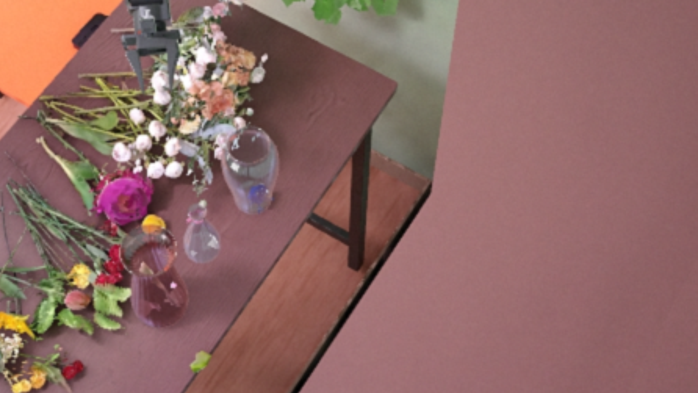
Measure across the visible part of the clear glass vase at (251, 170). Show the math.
Physical size: about 10.1 cm
Endpoints: (222, 170), (278, 170)
Size in the image = 278 - 222 = 56 px
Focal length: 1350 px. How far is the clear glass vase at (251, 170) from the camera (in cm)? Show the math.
Distance = focal length * physical size / size in the image = 1350 * 10.1 / 56 = 243.5 cm
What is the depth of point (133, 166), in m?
2.61
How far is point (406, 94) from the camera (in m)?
3.17
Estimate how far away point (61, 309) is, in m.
2.47
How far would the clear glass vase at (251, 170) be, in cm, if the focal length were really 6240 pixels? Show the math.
Distance = focal length * physical size / size in the image = 6240 * 10.1 / 56 = 1125.4 cm
